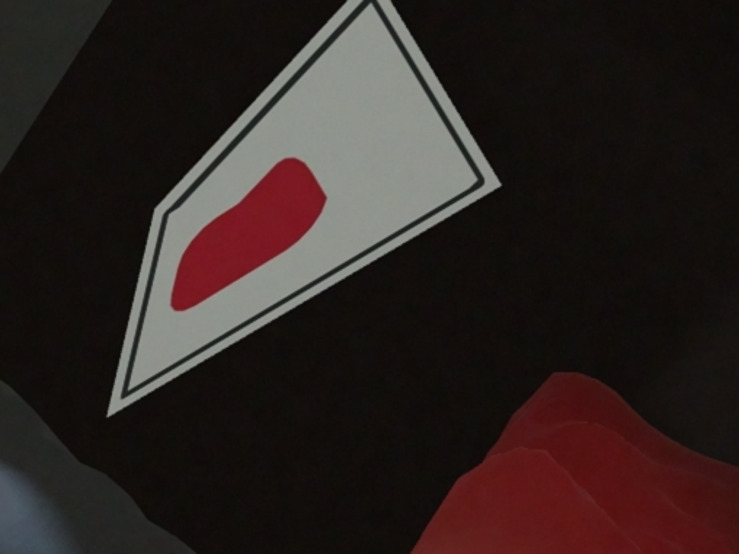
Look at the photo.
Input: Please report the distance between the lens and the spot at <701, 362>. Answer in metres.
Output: The camera is 0.321 metres from the spot at <701, 362>.
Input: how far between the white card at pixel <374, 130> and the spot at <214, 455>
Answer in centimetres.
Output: Estimated: 9.3 centimetres.
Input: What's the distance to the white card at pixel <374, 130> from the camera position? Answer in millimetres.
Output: Close to 327 millimetres.
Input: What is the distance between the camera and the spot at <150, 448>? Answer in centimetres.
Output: 36.4 centimetres.
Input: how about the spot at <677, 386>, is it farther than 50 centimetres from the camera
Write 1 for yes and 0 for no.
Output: 0
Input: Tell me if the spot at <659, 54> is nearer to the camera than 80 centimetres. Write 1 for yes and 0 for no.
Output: 1
